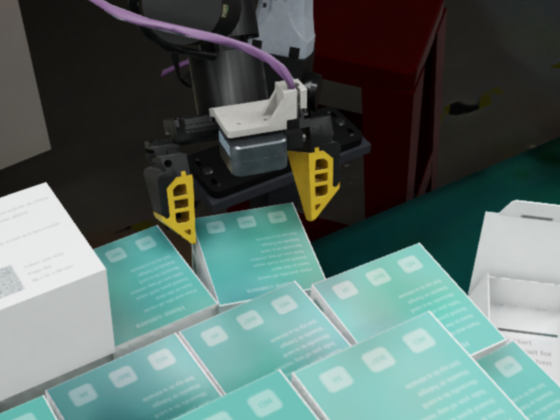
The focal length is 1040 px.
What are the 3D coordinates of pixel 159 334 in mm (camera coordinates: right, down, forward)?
(-89, 92, 771)

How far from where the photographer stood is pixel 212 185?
112.6 centimetres

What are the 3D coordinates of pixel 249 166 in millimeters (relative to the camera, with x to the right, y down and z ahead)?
(-21, -30, 735)

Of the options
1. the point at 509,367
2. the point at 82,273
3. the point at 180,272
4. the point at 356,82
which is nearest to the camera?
the point at 509,367

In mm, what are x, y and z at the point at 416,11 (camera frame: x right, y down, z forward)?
(240, -348, 1840)

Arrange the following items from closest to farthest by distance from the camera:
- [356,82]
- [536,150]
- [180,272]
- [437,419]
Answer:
[437,419], [180,272], [536,150], [356,82]

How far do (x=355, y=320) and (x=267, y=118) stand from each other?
169 mm

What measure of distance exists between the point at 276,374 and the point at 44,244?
247 mm

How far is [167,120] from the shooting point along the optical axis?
819mm

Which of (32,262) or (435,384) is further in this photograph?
(32,262)

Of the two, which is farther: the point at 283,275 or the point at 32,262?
the point at 283,275

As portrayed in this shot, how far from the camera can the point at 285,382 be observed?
51.9 centimetres

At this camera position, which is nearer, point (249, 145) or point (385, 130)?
point (249, 145)

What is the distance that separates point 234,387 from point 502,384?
0.164 m

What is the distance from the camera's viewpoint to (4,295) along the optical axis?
0.670m

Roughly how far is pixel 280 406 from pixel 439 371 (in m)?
0.085

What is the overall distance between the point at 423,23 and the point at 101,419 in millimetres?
1339

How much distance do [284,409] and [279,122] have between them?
0.921 ft

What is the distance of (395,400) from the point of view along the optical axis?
513 millimetres

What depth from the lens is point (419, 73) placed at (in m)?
1.765

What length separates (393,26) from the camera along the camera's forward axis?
5.912 ft

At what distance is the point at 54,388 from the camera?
0.616 m

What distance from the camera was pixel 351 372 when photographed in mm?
525
